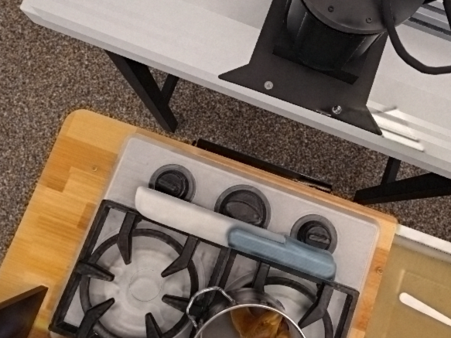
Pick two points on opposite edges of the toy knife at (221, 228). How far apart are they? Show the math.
Real size ≈ 20.4 cm
Opposite edges: (134, 199), (336, 267)
Size in pixels = √((336 - 134)² + (267 - 199)²) = 213 px
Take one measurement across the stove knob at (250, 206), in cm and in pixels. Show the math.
Real size ≈ 4.6 cm
Opposite edges: (224, 198), (266, 212)
Size in pixels = √((266 - 224)² + (212 - 198)²) = 44 px
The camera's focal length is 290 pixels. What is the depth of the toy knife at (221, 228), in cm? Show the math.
Distance = focal length · real size / size in pixels = 290 · 20.4 / 213 = 27.8 cm
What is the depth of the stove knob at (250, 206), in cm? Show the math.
Distance = focal length · real size / size in pixels = 290 · 4.6 / 44 = 30.3 cm
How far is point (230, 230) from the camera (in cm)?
28.3
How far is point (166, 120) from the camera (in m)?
0.76
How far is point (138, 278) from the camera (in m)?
0.30
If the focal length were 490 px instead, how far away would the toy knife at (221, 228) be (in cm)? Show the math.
Distance = focal length · real size / size in pixels = 490 · 20.4 / 213 = 46.9 cm
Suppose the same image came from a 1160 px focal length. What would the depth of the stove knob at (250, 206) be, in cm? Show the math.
Distance = focal length · real size / size in pixels = 1160 · 4.6 / 44 = 121.3 cm
